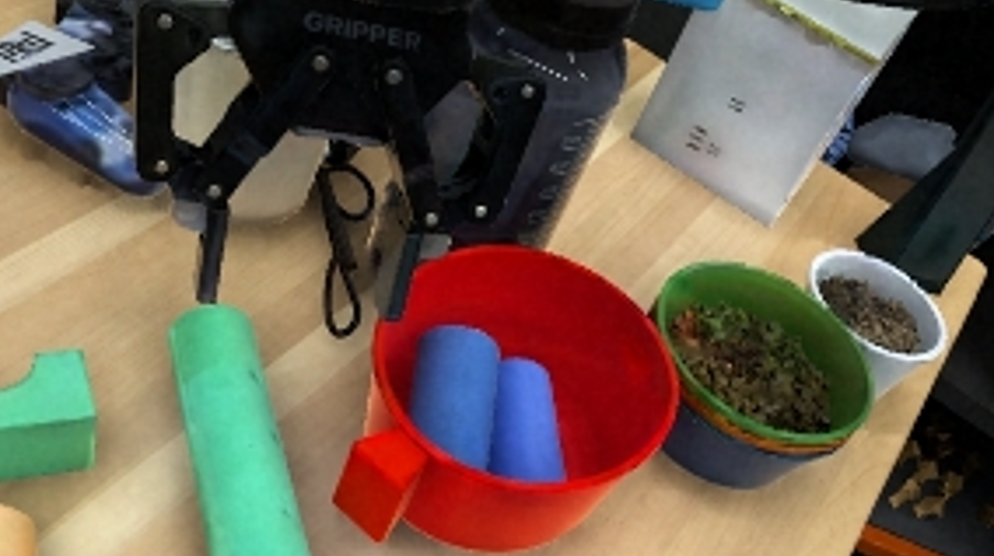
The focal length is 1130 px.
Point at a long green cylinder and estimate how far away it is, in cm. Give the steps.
Position in the image: (239, 452)
Endpoints: (192, 478), (286, 459)
Size in pixels = √((286 - 192)² + (478 - 459)²) = 96 px
Actual size ≈ 4.0 cm
Distance = focal length × actual size / size in pixels = 1130 × 4.0 / 96 = 47.1 cm
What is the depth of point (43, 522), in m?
0.47
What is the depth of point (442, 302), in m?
0.55
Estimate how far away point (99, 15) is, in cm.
65.2
